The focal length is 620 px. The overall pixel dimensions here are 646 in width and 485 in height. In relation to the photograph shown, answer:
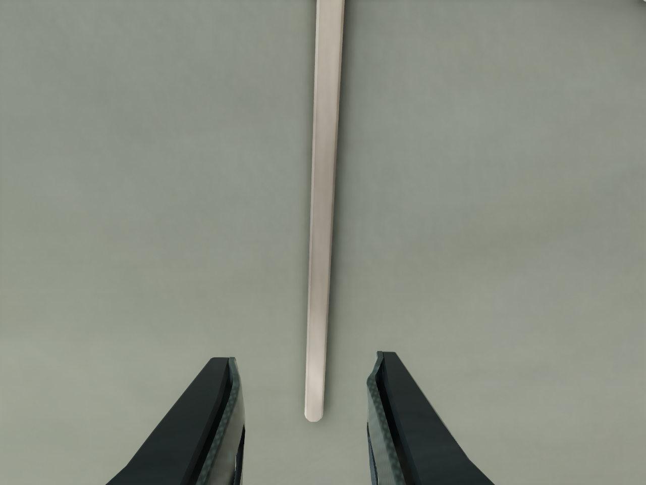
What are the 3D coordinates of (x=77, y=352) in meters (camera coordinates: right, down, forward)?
(-0.075, 0.034, 0.189)

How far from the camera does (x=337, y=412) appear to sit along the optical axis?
0.204 meters

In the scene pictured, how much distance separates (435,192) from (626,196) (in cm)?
5.0

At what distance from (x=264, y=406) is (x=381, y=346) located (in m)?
0.045

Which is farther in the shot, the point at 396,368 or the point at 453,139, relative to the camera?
the point at 453,139

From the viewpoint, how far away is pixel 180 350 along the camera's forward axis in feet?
0.621

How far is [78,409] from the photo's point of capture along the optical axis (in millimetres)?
202

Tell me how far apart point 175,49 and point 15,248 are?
0.073 m

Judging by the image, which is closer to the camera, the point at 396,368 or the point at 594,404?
the point at 396,368

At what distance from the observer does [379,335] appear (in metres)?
0.187

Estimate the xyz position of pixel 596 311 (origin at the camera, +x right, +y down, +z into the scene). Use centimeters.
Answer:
(8.1, 2.0, 18.3)

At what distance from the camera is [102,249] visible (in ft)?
0.556

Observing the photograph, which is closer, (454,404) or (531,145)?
(531,145)

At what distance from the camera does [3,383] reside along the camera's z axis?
0.196 m

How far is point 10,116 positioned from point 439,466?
0.129 metres

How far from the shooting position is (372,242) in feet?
0.555

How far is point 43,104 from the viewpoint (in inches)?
5.81

